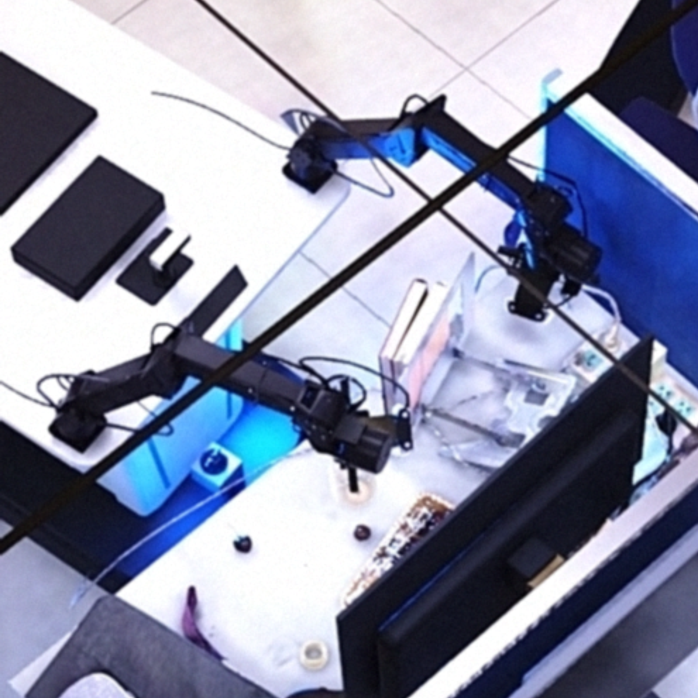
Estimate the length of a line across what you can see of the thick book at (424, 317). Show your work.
Actual size: about 16.4 cm
Edge pixels: (393, 374), (444, 282)
Size in the image = sqrt((444 - 393)^2 + (374 - 282)^2) = 105 px
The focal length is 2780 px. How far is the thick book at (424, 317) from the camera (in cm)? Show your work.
Distance = focal length * actual size / size in the image = 2780 * 16.4 / 105 = 434.2 cm
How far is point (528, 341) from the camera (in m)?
4.439
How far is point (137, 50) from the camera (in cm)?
474.1
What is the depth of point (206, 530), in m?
4.274
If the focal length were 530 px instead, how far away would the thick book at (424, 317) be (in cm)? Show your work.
Distance = focal length * actual size / size in the image = 530 * 16.4 / 105 = 82.8 cm
